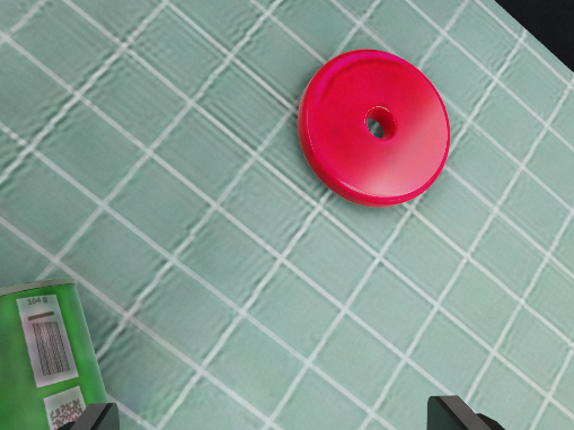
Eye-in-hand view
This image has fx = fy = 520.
How wide is the red round disc where the fingers would close on it? (Unit: cm)
9.5 cm
How far does the camera sit from the red round disc? (Unit: cm)
30.1 cm
